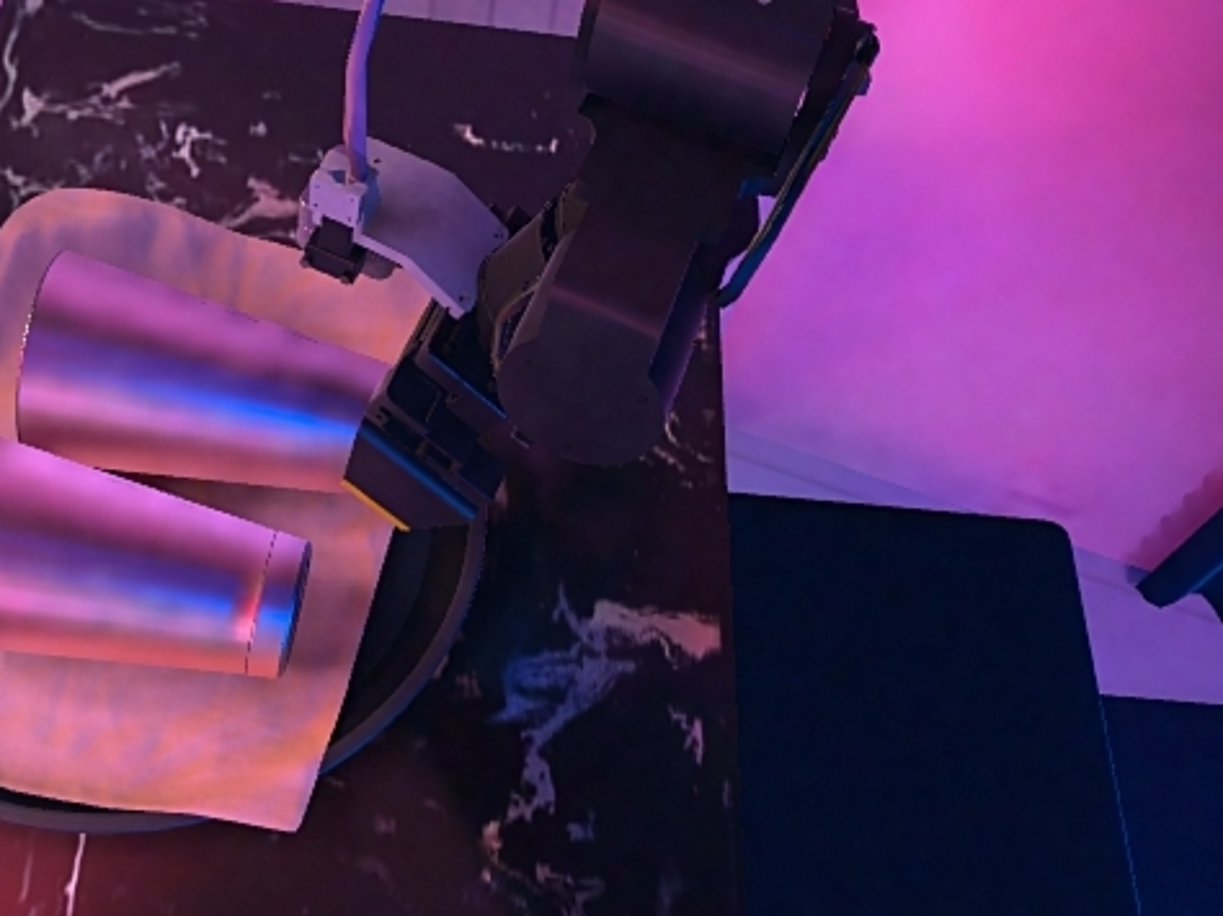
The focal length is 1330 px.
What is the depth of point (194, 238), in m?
0.674
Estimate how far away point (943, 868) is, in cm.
93.5
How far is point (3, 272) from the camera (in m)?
0.644
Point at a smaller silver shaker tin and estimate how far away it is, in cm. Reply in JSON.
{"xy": [99, 568], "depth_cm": 52.2}
